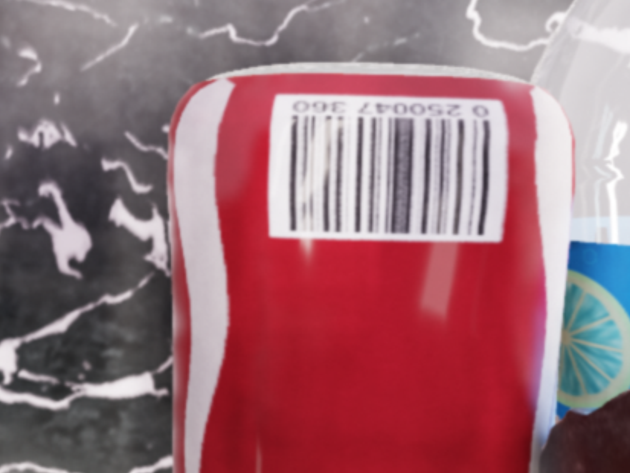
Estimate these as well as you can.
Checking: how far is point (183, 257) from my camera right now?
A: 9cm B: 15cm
A
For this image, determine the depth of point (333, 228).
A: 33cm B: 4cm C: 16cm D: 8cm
D
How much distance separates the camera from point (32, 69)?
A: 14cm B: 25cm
A
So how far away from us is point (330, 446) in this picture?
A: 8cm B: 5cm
A
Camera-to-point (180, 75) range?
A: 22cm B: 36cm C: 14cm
C
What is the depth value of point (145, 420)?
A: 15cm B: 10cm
A
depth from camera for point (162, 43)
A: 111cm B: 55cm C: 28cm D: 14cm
D
